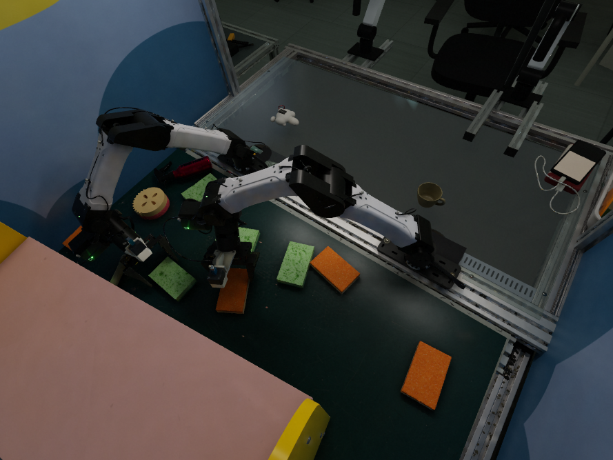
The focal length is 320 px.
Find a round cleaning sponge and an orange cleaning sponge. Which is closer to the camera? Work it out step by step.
Round cleaning sponge: at (156, 198), depth ≈ 99.7 cm
Orange cleaning sponge: at (338, 267), depth ≈ 83.0 cm
Compare the depths: 83.0 < 99.7
Closer to the camera: orange cleaning sponge
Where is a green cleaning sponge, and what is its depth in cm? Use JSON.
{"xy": [172, 272], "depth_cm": 87.1}
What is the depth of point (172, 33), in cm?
100.2
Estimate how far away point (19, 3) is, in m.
0.70
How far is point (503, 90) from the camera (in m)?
1.14
